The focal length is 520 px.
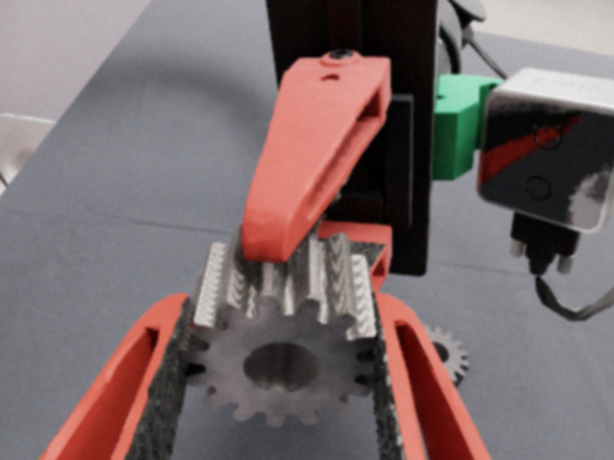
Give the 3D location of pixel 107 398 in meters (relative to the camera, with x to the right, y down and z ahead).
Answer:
(-0.035, 0.029, 0.091)

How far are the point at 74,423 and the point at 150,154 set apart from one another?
408 mm

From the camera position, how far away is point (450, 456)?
86 mm

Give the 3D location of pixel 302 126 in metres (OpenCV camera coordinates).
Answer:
(-0.001, -0.025, 0.122)

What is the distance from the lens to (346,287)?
103mm

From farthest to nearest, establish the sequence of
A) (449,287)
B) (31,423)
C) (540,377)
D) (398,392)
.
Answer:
(449,287)
(540,377)
(31,423)
(398,392)

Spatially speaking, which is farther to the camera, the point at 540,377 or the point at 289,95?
the point at 540,377

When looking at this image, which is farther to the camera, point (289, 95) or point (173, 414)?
point (289, 95)

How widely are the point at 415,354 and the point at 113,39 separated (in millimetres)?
1274

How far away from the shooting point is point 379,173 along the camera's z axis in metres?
0.18

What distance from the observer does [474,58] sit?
75.8cm

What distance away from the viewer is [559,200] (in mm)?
161

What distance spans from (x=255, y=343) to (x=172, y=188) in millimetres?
353

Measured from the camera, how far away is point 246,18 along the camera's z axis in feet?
2.39

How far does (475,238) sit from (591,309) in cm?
24.3

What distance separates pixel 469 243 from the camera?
17.54 inches

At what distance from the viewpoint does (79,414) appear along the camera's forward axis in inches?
3.29

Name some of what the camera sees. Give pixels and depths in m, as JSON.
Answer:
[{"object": "metal gear", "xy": [230, 342], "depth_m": 0.102}]
